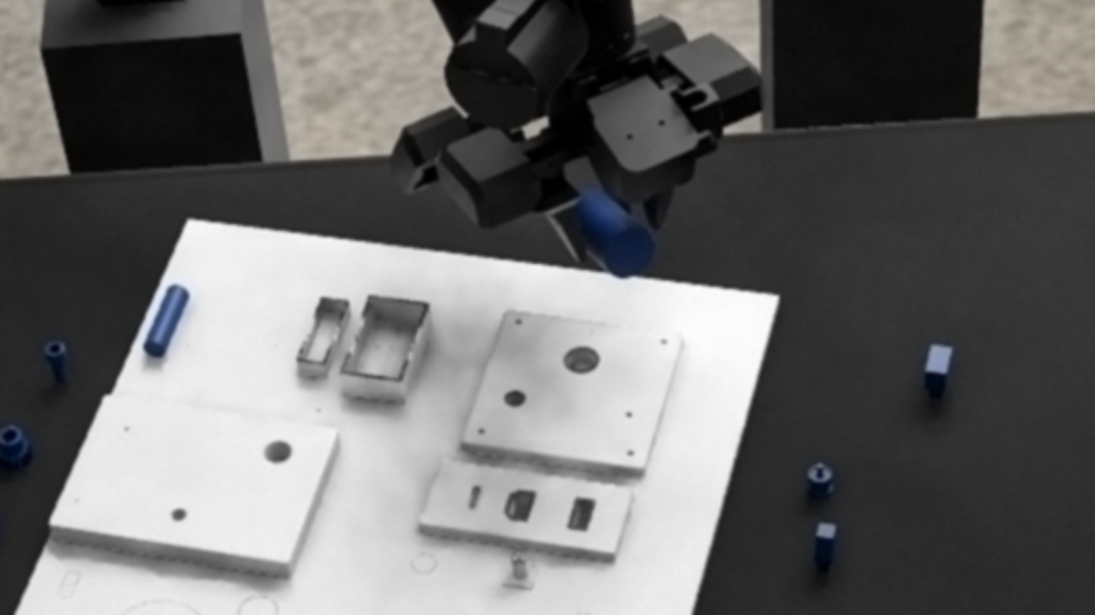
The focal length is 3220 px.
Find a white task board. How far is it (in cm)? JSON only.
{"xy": [426, 559], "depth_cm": 187.0}
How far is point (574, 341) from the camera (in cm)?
195.5
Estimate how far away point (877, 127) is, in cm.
205.8
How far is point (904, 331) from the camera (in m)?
1.942
